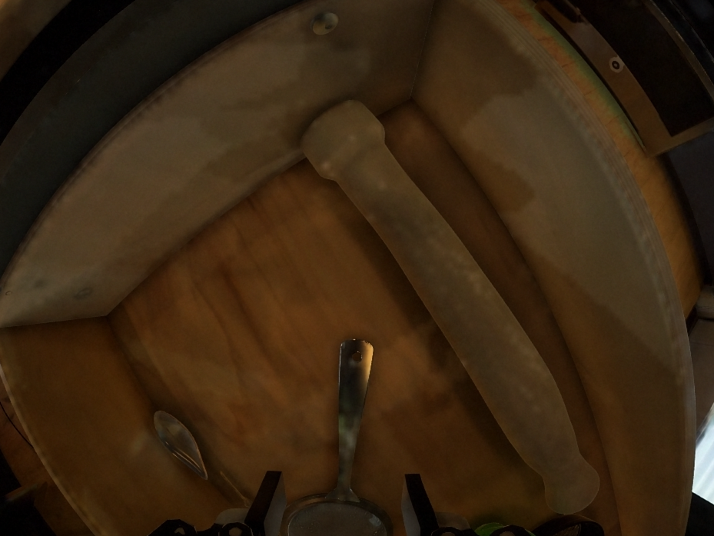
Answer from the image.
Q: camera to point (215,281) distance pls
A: 16.0 cm
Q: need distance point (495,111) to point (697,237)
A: 157.9 cm
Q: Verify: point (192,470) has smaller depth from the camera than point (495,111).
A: no
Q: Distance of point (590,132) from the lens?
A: 7.3 cm
